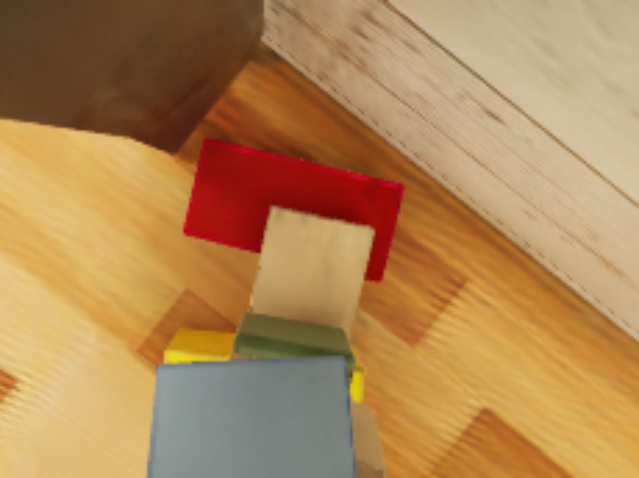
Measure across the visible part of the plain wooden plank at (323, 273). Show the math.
Actual size ~ 2.9 cm
Endpoints: (258, 259), (363, 283)
Apparent size = sqrt((363 - 258)**2 + (283 - 259)**2) = 108 px
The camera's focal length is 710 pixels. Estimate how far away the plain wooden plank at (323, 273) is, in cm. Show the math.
Depth = focal length * actual size / apparent size = 710 * 2.9 / 108 = 19.1 cm
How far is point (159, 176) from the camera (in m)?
0.236
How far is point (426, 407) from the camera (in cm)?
24.1
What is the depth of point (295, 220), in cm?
19.1
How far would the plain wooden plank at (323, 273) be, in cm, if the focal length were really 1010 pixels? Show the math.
Depth = focal length * actual size / apparent size = 1010 * 2.9 / 108 = 27.1 cm
